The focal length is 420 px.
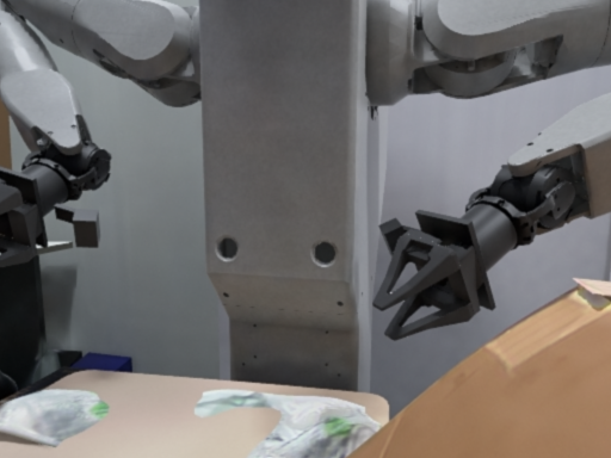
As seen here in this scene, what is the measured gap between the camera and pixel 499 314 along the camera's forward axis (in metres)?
0.919

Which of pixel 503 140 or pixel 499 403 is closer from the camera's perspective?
pixel 499 403

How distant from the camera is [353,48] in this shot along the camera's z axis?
1.469ft

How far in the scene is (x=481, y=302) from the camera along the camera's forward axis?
15.75 inches

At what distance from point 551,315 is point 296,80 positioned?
366 mm

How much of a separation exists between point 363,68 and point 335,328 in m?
0.321

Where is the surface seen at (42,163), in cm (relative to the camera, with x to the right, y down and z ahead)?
(-33.5, -8.2, 55.9)

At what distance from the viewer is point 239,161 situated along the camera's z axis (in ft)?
1.619

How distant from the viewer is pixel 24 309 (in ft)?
4.335

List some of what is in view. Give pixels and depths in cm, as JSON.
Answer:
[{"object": "white plastic packaging", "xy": [329, 439], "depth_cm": 37.9}]

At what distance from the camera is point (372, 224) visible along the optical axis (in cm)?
64.0

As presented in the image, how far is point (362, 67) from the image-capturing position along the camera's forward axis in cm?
48.2

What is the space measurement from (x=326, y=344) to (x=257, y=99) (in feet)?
1.036

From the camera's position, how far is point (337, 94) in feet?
1.493

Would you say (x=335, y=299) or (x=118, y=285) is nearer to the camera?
(x=335, y=299)

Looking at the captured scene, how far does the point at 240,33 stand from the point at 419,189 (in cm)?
57.6

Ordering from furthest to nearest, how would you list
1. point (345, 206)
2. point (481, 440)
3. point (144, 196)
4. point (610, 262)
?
point (144, 196)
point (610, 262)
point (345, 206)
point (481, 440)

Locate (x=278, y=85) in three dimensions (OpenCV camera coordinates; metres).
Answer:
(-0.029, -0.158, 0.472)
